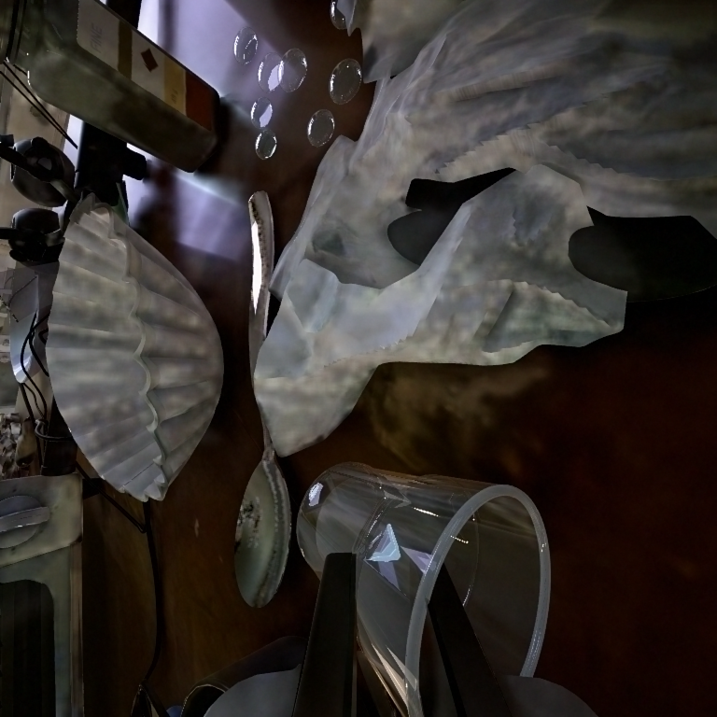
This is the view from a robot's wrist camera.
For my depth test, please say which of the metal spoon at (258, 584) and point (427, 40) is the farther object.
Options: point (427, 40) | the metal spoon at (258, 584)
the metal spoon at (258, 584)
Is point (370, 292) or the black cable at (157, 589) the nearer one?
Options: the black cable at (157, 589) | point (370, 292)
point (370, 292)
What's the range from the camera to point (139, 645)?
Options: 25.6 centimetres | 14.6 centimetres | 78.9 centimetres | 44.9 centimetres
25.6 centimetres
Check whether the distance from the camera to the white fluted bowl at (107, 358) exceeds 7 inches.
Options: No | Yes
Yes
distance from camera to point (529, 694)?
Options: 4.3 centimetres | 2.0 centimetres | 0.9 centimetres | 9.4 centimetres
4.3 centimetres
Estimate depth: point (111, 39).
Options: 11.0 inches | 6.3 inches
6.3 inches
